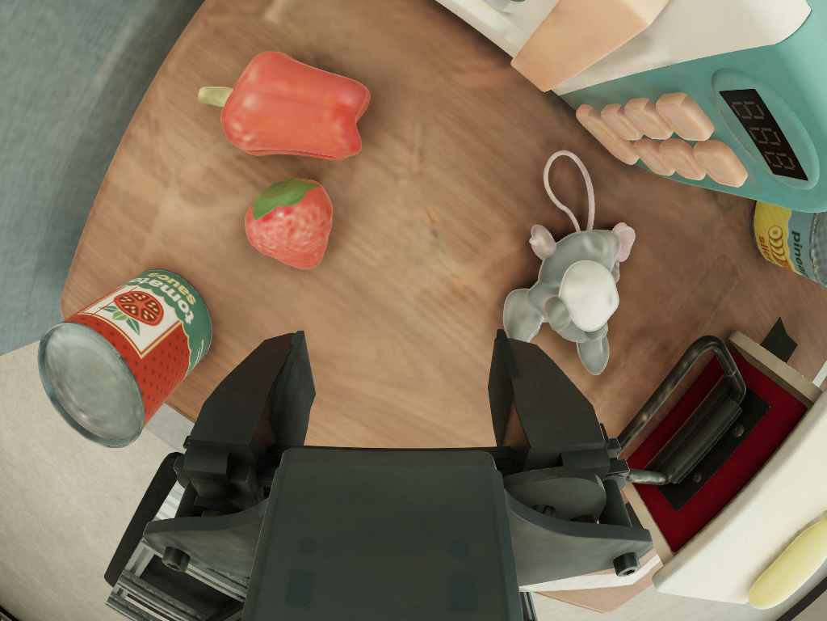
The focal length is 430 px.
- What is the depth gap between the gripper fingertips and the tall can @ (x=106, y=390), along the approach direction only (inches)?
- Approximately 0.5 in
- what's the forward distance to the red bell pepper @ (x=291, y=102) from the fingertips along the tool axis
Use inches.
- Approximately 2.9 in
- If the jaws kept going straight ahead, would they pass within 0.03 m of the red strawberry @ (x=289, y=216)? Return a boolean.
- False
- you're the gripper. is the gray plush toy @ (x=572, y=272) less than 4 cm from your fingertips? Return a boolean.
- False
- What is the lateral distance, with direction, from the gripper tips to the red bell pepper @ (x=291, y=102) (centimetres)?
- Left by 4.4 cm
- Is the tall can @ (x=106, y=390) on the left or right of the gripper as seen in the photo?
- Left
